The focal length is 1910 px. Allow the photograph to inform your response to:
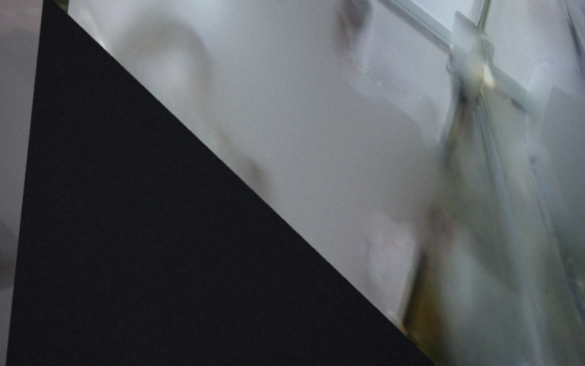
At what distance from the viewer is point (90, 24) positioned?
2159 mm
